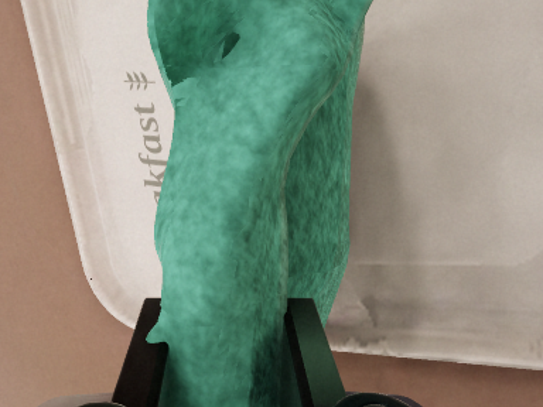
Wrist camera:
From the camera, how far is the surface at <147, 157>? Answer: 22.5 cm
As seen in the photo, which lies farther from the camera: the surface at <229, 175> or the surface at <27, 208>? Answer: The surface at <27, 208>
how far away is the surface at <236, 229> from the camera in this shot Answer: 8.6 cm
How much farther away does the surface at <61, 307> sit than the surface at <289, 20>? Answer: 18.3 cm
